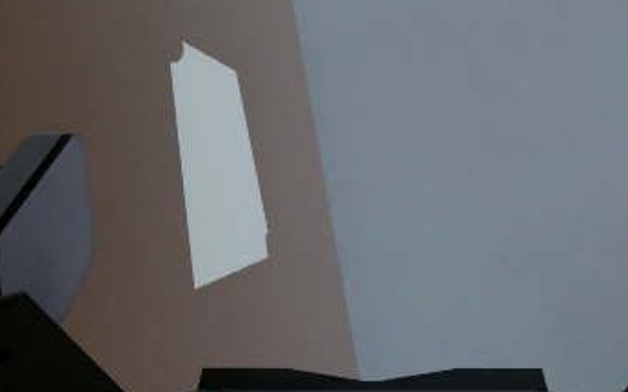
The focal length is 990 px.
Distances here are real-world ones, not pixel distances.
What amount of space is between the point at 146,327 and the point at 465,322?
4.244ft

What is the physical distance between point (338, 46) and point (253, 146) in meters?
1.088

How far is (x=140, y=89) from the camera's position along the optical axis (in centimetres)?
37.5

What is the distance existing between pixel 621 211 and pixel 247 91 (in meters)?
1.121

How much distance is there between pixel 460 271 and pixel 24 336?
5.015ft

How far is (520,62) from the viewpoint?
1561 mm

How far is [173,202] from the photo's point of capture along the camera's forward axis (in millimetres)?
392

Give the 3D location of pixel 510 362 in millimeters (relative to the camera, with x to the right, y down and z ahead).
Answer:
(311, 261, 1581)

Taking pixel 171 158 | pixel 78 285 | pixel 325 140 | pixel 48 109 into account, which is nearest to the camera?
pixel 78 285

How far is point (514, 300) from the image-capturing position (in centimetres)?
157.7

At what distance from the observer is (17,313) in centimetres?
8.9

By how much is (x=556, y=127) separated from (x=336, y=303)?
935mm

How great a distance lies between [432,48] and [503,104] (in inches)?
5.69

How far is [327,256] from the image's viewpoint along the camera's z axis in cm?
71.2

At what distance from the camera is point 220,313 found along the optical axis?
16.94 inches

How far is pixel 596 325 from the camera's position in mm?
1558

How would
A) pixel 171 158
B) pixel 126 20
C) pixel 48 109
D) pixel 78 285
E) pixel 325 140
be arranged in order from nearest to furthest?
pixel 78 285 < pixel 48 109 < pixel 126 20 < pixel 171 158 < pixel 325 140

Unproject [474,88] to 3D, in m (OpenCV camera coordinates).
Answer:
(0.256, -0.172, 1.574)

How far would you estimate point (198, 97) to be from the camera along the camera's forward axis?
45.2cm

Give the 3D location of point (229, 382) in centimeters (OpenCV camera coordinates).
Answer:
(-0.8, 1.7, 9.1)

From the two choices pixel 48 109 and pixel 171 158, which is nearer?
pixel 48 109

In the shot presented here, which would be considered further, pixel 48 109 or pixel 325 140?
pixel 325 140
